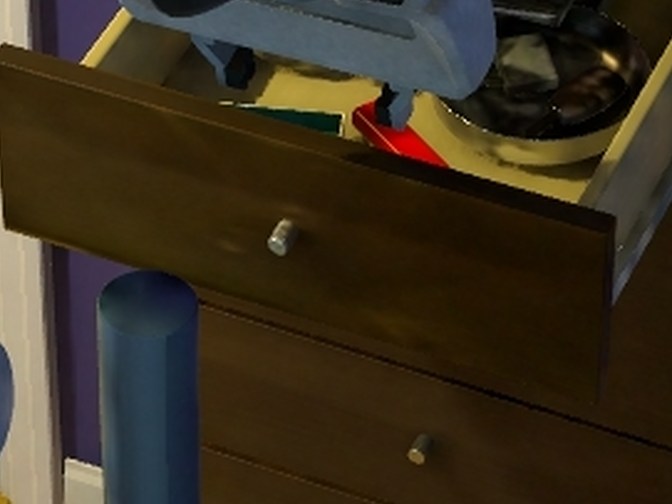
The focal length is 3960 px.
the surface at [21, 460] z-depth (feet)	11
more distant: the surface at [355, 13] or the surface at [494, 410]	surface at [494, 410]
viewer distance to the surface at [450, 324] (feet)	7
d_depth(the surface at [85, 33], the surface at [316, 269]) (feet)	3
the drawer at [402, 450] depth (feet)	8
